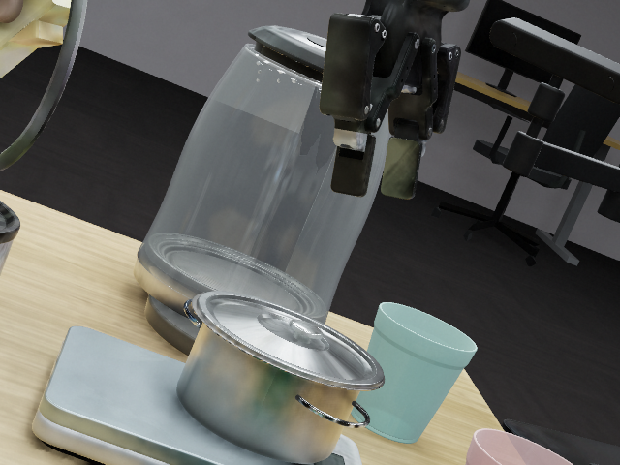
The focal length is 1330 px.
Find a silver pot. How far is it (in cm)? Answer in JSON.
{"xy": [262, 398], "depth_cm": 74.6}
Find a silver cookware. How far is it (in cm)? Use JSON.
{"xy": [349, 368], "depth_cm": 78.1}
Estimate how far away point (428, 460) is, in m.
0.951
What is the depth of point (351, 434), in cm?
93.6
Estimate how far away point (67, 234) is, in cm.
112.5
